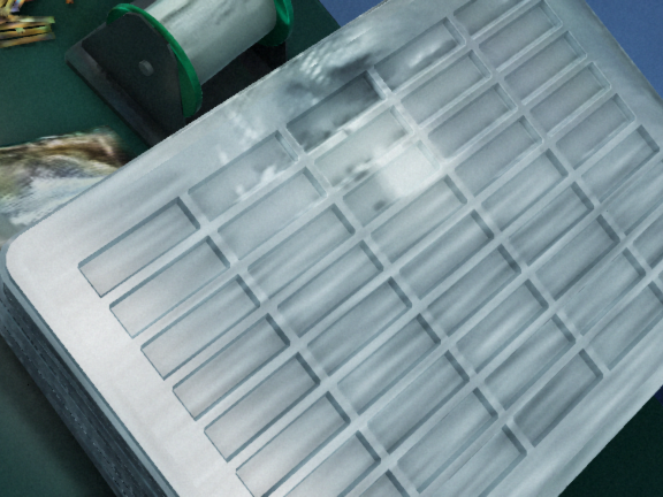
Can you tell how far the surface at x=58, y=345 is from the camera (m)? Answer in JSON. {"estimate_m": 0.374}
Which object, the surface at x=42, y=337 or the surface at x=609, y=311, has more distance to the camera? Answer in JSON. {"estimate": "surface at x=609, y=311"}
How distant is the surface at x=389, y=55 from the surface at x=241, y=425 (m)? Answer in JSON. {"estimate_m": 0.197}
what is distance of the surface at x=389, y=55 to the camera
(in m) Answer in JSON. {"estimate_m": 0.458}
Quick one: depth of the surface at x=592, y=134 (m)? Answer in JSON. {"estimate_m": 0.489}
From the camera's point of view, is the surface at x=241, y=425 or the surface at x=47, y=52 farther away? Answer in JSON. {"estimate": "surface at x=47, y=52"}
The surface at x=58, y=345 to the surface at x=42, y=337, how far (m)? Answer in JSON. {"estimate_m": 0.019}
What's the straight distance from the surface at x=609, y=311 over to the surface at x=592, y=134 (m)? Answer in JSON. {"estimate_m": 0.097}
